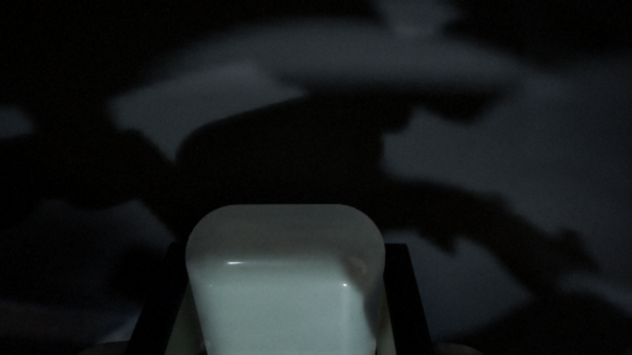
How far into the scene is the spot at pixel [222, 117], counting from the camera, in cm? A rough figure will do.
approx. 9 centimetres
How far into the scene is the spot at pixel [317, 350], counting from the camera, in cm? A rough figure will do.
approx. 10 centimetres
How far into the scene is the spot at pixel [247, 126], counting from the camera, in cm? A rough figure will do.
approx. 10 centimetres
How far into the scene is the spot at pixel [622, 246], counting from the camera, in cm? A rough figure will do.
approx. 10 centimetres
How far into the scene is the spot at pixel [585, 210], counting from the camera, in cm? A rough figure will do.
approx. 10 centimetres
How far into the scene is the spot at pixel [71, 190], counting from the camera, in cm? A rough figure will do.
approx. 9 centimetres
